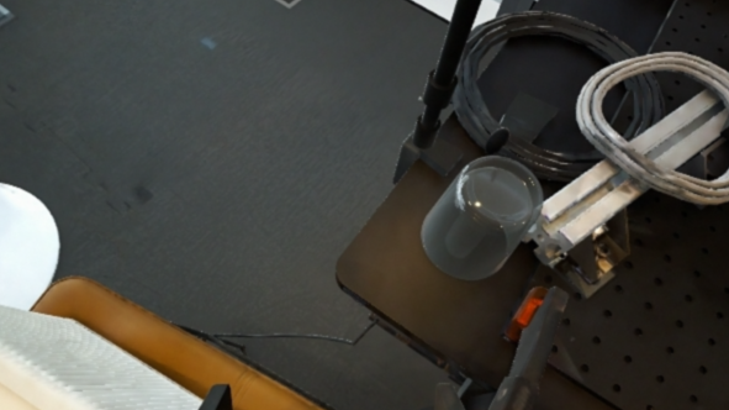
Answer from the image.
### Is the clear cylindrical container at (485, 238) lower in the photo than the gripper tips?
No

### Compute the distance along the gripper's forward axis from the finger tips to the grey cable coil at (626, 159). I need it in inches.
6.0 inches

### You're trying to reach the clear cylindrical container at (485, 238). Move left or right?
Right

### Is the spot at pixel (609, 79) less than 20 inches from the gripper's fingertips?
Yes

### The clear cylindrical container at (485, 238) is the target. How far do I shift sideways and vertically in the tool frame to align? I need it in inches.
Right by 4.0 inches and up by 1.8 inches

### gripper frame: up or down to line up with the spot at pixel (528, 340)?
Down

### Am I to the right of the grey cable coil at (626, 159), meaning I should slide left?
No

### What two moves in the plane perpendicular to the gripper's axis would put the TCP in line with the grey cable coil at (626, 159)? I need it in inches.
Right by 8.7 inches and up by 3.9 inches

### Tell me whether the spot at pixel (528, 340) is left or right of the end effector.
Right

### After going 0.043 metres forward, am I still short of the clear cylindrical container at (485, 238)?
Yes

